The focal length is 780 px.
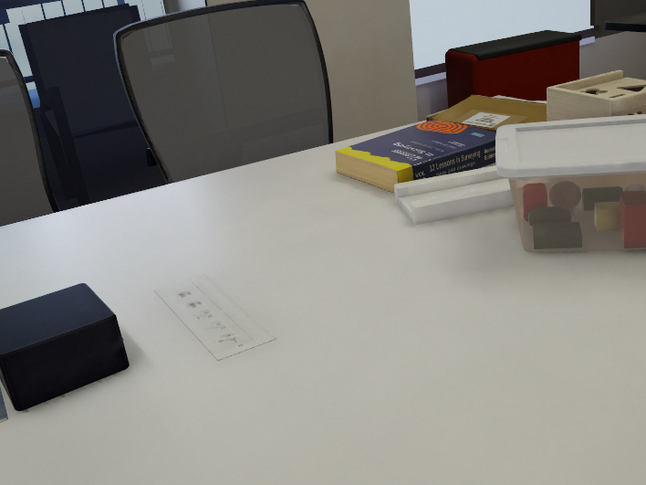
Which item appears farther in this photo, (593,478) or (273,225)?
(273,225)

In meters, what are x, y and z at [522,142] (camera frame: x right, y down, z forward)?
(0.261, -0.131, 1.027)

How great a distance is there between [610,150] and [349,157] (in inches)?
19.64

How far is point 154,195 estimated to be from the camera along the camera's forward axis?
1.416m

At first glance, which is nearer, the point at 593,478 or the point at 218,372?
the point at 593,478

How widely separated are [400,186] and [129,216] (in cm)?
46.3

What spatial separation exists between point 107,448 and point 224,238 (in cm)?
49.9

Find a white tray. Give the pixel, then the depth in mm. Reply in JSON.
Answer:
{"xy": [464, 200], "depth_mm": 1121}

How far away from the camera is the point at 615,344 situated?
30.10 inches

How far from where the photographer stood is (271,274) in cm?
102.5

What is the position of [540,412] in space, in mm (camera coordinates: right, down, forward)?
(190, 148, 680)

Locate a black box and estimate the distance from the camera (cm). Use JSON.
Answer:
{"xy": [57, 351], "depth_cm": 79.0}

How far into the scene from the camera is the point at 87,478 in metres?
0.674

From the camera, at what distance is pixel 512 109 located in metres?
1.436

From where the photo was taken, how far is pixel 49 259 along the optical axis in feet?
3.868

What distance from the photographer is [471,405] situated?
701 millimetres

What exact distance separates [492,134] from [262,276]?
0.536 meters

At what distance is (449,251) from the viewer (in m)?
1.020

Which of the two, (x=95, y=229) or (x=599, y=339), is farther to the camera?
(x=95, y=229)
